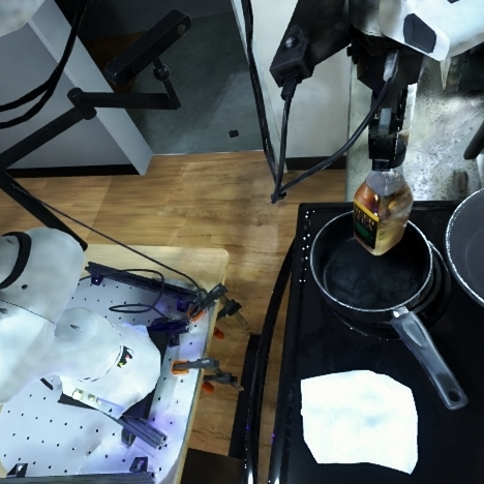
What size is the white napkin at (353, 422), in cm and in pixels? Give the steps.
Real size ≈ 16.8 cm
Opposite edges: (303, 422), (416, 422)
Size in pixels = 416 − 303 = 113 px
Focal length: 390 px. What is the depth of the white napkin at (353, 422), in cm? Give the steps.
Depth = focal length × real size ÷ size in pixels = 390 × 16.8 ÷ 113 = 58.0 cm
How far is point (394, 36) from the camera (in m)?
0.306
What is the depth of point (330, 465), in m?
0.583
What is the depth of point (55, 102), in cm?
201.5
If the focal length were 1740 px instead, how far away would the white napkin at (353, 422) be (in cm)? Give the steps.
Depth = focal length × real size ÷ size in pixels = 1740 × 16.8 ÷ 113 = 258.7 cm
